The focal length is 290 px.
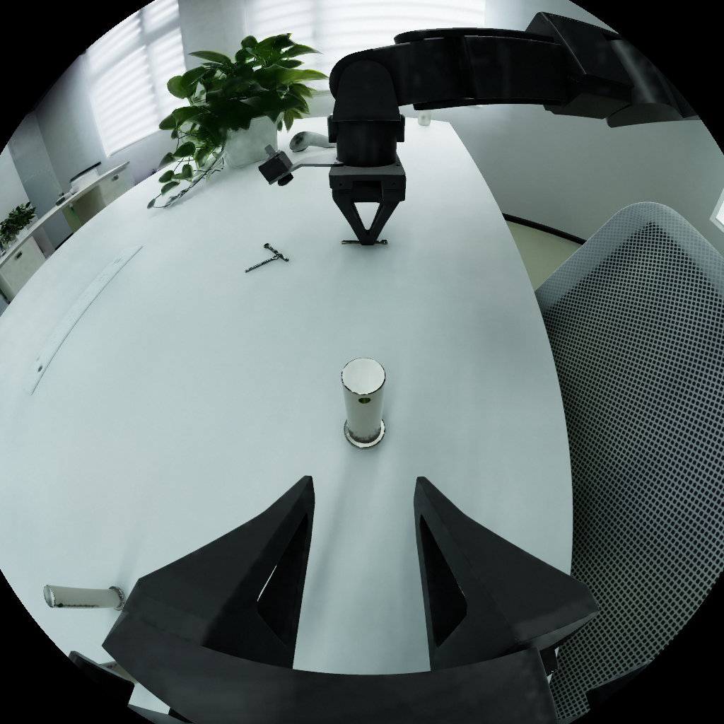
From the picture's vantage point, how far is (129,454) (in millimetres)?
166

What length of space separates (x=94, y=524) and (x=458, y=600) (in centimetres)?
25.3

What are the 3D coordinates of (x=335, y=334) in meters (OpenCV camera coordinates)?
(-0.022, -0.023, 0.232)

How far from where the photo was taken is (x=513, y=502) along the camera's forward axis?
0.15 meters

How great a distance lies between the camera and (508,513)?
0.15m

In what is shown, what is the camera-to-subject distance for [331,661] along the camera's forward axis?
0.10 meters

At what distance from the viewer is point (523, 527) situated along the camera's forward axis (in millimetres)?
139

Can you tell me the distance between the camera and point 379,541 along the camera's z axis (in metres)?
0.14

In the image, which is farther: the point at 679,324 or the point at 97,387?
the point at 97,387

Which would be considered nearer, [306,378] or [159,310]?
[306,378]

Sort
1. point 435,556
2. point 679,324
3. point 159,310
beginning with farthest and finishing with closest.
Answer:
point 159,310, point 679,324, point 435,556

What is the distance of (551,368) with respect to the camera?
209mm

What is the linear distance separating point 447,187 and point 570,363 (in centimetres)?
39.1

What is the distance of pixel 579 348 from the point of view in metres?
0.21

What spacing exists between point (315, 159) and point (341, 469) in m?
0.27

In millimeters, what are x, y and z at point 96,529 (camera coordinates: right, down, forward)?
(-205, 129, 126)

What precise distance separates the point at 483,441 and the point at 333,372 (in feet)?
0.39

